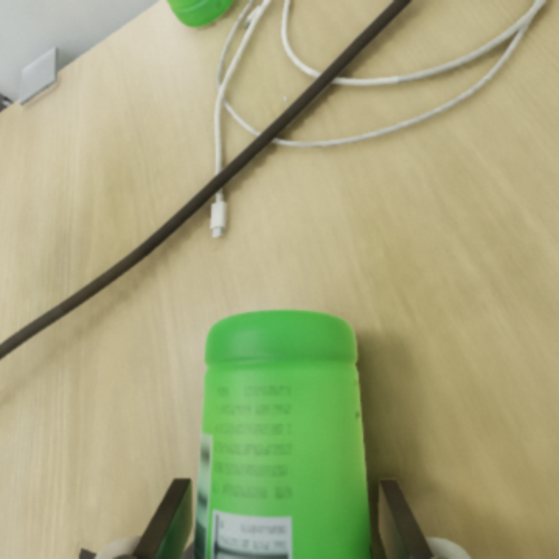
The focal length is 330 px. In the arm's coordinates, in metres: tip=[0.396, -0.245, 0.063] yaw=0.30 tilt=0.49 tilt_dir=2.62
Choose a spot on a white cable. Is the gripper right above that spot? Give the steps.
White cable: at (486, 48)
Where the gripper would land: (300, 478)
Error right in the image ≈ 0.117 m
Error up in the image ≈ 0.226 m
Image right, in the arm's axes = (cos(yaw), sin(yaw)) = (cos(0.30), sin(0.30)) = (0.955, 0.296)
Image up, in the arm's axes = (-sin(yaw), cos(yaw)) = (-0.296, 0.955)
Move = error right × image right + error up × image up = 0.117 × (0.955, 0.296) + 0.226 × (-0.296, 0.955) = (0.045, 0.250) m
New position = tip + move = (0.396, -0.245) + (0.045, 0.250) = (0.441, 0.005) m
Distance to move = √(0.045² + 0.250²) = 0.254 m
Lined up (within 0.02 m)? 0.254 ≥ 0.02, so no
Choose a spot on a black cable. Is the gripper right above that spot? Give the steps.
Black cable: at (20, 336)
Where the gripper would land: (300, 478)
Error right in the image ≈ -0.186 m
Error up in the image ≈ 0.075 m
Image right, in the arm's axes = (cos(yaw), sin(yaw)) = (cos(0.30), sin(0.30)) = (0.955, 0.296)
Image up, in the arm's axes = (-sin(yaw), cos(yaw)) = (-0.296, 0.955)
Move = error right × image right + error up × image up = -0.186 × (0.955, 0.296) + 0.075 × (-0.296, 0.955) = (-0.200, 0.017) m
New position = tip + move = (0.396, -0.245) + (-0.200, 0.017) = (0.196, -0.228) m
Distance to move = √((-0.200)² + 0.017²) = 0.201 m
Lined up (within 0.02 m)? 0.201 ≥ 0.02, so no
